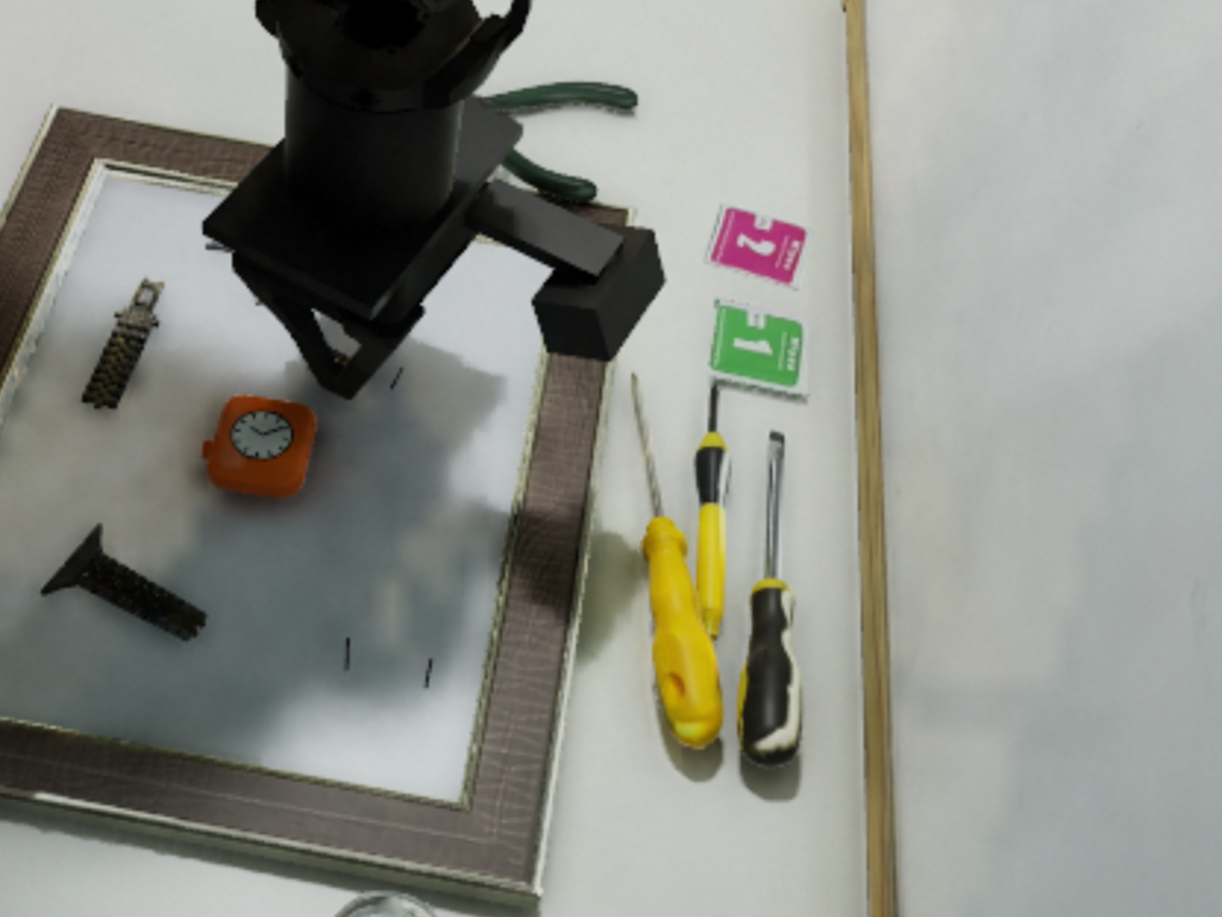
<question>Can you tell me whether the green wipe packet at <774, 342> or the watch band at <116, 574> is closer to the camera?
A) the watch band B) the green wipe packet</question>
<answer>A)</answer>
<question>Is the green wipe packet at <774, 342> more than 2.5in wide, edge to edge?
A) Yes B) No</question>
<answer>B)</answer>
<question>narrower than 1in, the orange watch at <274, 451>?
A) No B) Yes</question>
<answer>A)</answer>
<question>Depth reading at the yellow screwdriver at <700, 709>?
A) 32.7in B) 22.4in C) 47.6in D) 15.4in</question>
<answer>B)</answer>
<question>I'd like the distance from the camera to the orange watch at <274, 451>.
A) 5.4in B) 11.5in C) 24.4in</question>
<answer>C)</answer>
